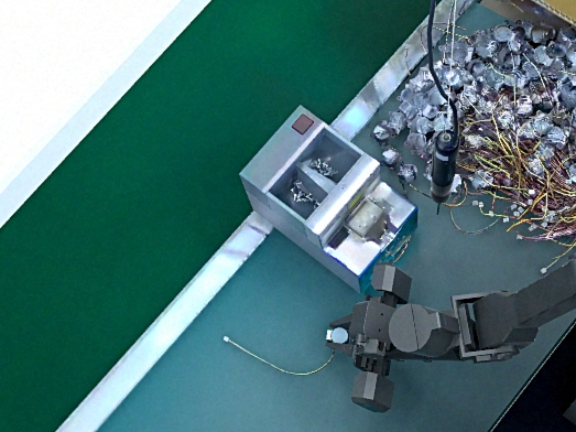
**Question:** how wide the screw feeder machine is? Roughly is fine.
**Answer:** 0.2 meters.

